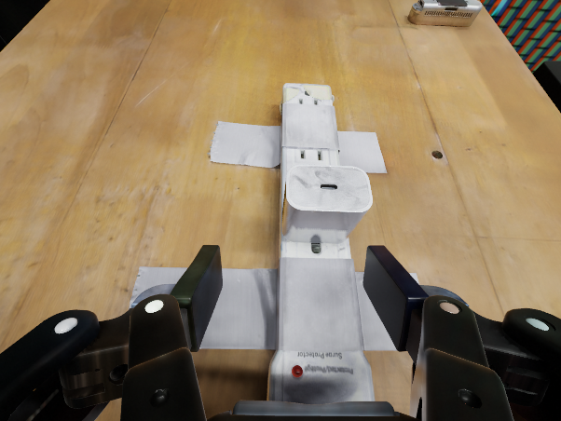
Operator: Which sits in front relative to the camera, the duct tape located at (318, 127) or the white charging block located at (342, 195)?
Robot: The white charging block.
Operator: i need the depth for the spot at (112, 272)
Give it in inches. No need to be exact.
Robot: About 7 inches.
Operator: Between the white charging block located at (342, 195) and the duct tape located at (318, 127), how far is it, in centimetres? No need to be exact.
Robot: About 10 centimetres.
